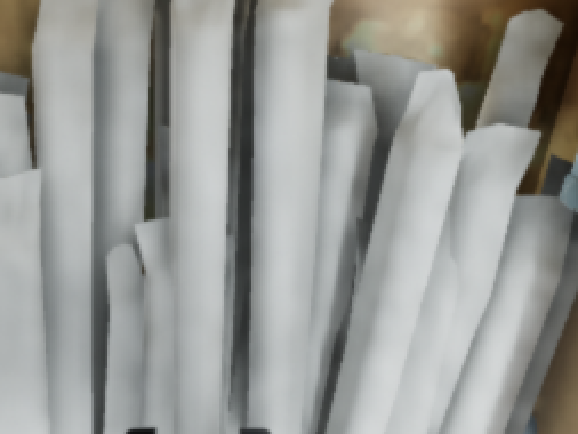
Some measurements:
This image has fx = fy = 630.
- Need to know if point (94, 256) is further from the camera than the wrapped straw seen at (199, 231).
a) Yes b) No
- a)
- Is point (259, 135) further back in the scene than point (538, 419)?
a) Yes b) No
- b)
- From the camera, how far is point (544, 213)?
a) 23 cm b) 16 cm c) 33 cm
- b)
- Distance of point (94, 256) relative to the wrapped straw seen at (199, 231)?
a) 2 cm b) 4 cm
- b)
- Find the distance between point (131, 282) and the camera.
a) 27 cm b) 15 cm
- b)
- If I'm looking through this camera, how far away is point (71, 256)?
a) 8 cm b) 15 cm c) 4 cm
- b)
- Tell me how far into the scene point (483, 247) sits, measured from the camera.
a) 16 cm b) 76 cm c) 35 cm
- a)
